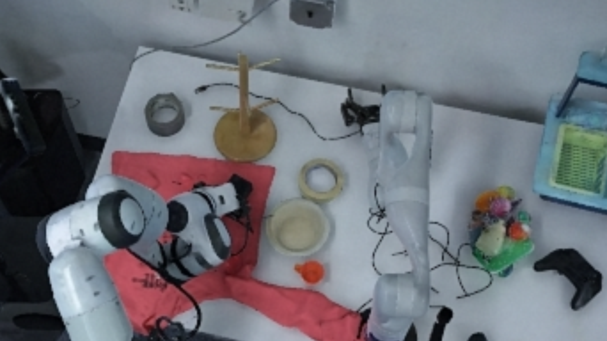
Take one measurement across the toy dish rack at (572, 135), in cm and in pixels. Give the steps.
True size ≈ 15.9 cm
Edge pixels: (575, 191), (588, 128)
Apparent size = √((588 - 575)² + (191 - 128)²) = 64 px
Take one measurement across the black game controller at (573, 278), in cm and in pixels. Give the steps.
True size ≈ 14.5 cm
Edge pixels: (549, 254), (593, 298)
Apparent size = √((593 - 549)² + (298 - 254)²) = 62 px
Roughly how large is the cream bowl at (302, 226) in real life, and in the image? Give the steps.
True size ≈ 16.2 cm
Edge pixels: (275, 250), (319, 206)
Apparent size = √((319 - 275)² + (250 - 206)²) = 62 px
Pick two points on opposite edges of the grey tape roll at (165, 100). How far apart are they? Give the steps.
True size ≈ 11.4 cm
Edge pixels: (161, 94), (167, 136)
Apparent size = √((167 - 161)² + (136 - 94)²) = 42 px
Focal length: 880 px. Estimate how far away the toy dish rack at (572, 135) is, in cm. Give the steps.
Distance = focal length × true size / apparent size = 880 × 15.9 / 64 = 218.6 cm
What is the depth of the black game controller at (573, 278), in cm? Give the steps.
Distance = focal length × true size / apparent size = 880 × 14.5 / 62 = 205.8 cm
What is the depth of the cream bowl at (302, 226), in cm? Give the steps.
Distance = focal length × true size / apparent size = 880 × 16.2 / 62 = 229.9 cm
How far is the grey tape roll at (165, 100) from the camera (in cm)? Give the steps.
Distance = focal length × true size / apparent size = 880 × 11.4 / 42 = 238.9 cm
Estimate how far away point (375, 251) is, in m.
2.136
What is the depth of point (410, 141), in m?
2.305
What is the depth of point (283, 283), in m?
2.172
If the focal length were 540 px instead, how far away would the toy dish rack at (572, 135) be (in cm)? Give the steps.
Distance = focal length × true size / apparent size = 540 × 15.9 / 64 = 134.2 cm
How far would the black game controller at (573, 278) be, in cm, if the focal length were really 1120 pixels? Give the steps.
Distance = focal length × true size / apparent size = 1120 × 14.5 / 62 = 261.9 cm
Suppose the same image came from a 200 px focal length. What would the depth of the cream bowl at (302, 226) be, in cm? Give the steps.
Distance = focal length × true size / apparent size = 200 × 16.2 / 62 = 52.3 cm
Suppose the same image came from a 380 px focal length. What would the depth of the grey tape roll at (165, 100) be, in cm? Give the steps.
Distance = focal length × true size / apparent size = 380 × 11.4 / 42 = 103.1 cm
